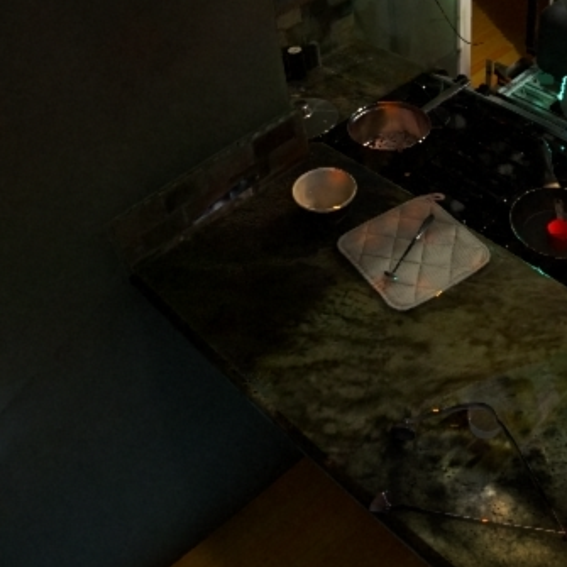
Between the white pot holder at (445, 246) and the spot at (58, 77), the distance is 68 centimeters.
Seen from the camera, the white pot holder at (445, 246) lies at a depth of 111 centimeters.
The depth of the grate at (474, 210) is 134 centimeters.
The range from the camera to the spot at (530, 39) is 197 centimeters.
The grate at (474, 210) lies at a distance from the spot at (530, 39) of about 99 centimeters.
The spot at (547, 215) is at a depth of 128 centimeters.
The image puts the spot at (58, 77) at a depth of 90 centimeters.
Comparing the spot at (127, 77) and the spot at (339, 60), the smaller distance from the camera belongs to the spot at (127, 77).
